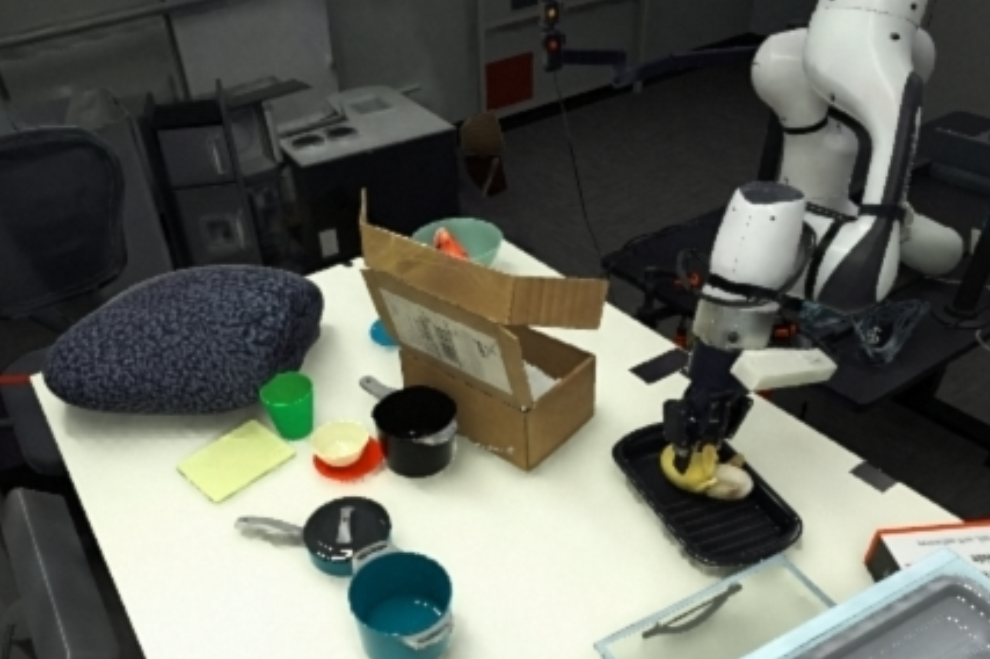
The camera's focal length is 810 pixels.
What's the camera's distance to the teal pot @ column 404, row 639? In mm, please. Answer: 832 millimeters.
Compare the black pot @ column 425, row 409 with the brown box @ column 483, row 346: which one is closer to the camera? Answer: The brown box.
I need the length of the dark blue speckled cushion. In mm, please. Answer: 389 millimeters.
